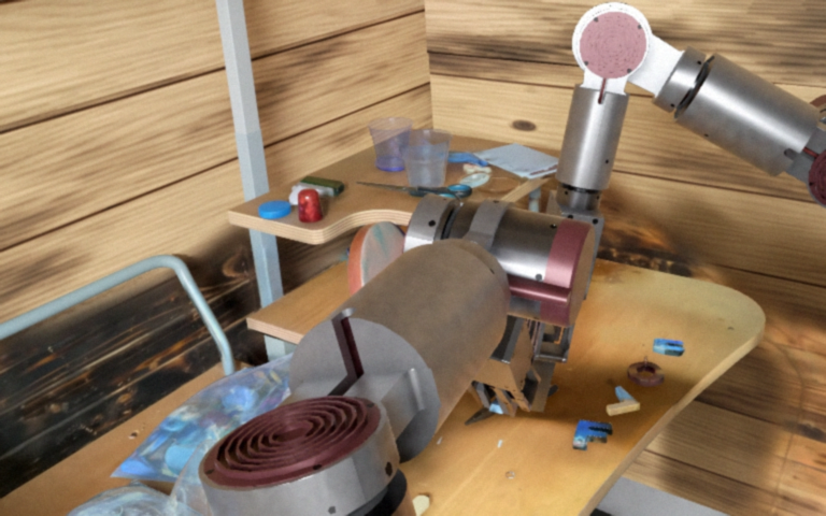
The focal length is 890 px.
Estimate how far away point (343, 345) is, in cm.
39.3
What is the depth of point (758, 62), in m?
1.260
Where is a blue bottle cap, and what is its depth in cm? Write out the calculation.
Pixel: (273, 206)
Edges: (259, 211), (291, 207)
Apparent size = √((291 − 259)² + (211 − 207)²) = 32 px
Real size ≈ 4.1 cm
Distance = focal length × real size / apparent size = 890 × 4.1 / 32 = 114.0 cm
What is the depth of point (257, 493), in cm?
30.7
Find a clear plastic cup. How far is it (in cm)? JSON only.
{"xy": [432, 160], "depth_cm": 118.1}
